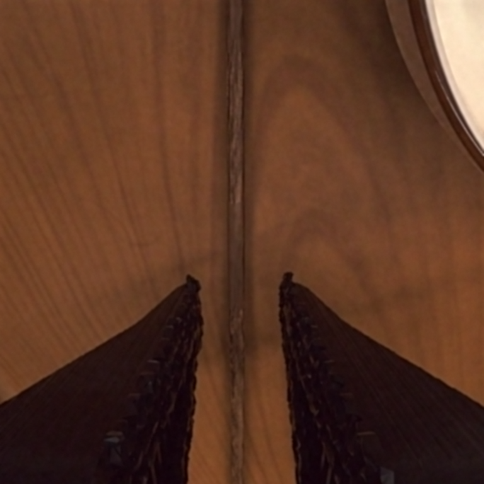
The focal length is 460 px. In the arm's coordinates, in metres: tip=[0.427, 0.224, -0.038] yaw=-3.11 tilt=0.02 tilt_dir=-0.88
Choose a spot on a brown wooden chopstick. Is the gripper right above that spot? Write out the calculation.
Brown wooden chopstick: at (234, 150)
Spot straight below the gripper: (242, 257)
Offset right in the image ≈ -0.002 m
Offset up in the image ≈ 0.035 m
Image right, in the arm's axes = (cos(yaw), sin(yaw)) = (cos(-3.11), sin(-3.11)) = (-1.000, -0.032)
Image up, in the arm's axes = (-sin(yaw), cos(yaw)) = (0.032, -1.000)
Move = offset right × image right + offset up × image up = -0.002 × (-1.000, -0.032) + 0.035 × (0.032, -1.000) = (0.003, -0.035) m
Target = tip + move = (0.427, 0.224) + (0.003, -0.035) = (0.430, 0.189) m
Length of the move = √(0.003² + (-0.035)²) = 0.035 m
Lined up (within 0.02 m)? 0.035 ≥ 0.02, so no
